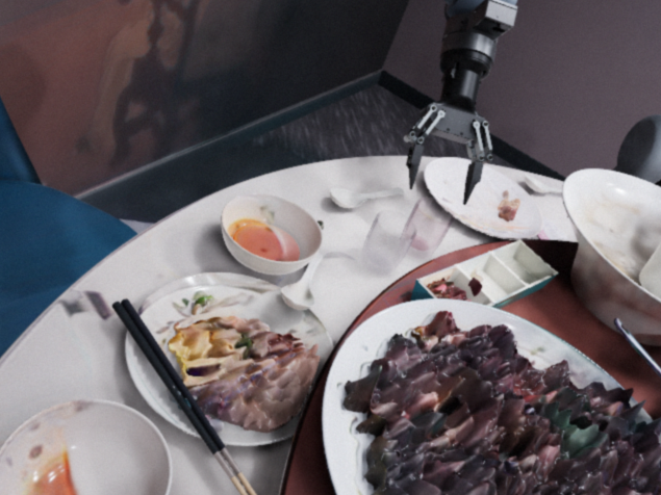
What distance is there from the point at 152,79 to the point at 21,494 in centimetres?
146.4

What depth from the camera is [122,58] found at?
5.178 ft

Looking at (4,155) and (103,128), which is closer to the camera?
(4,155)

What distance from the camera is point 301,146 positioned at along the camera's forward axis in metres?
2.47

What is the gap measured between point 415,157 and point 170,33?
3.681 feet

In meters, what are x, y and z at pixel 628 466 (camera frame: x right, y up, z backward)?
(0.271, -0.199, -0.556)

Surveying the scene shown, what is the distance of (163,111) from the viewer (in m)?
1.85

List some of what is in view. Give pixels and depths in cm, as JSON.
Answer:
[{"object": "food scrap", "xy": [505, 206], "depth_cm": 98.4}, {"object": "white bowl", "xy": [293, 240], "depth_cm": 75.2}, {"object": "big dish", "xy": [543, 342], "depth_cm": 64.7}]

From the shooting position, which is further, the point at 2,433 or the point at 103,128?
the point at 103,128

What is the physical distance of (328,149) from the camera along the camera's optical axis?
2.52 meters

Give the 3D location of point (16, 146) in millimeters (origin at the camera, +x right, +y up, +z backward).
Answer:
(-591, 191, -1149)

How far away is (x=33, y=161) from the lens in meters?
1.53

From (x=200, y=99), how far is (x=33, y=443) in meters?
1.65

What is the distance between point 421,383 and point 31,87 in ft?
4.06

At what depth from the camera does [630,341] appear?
1.886 ft

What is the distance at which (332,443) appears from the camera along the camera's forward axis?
47.0 centimetres

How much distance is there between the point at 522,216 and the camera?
1003 millimetres

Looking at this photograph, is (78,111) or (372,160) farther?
(78,111)
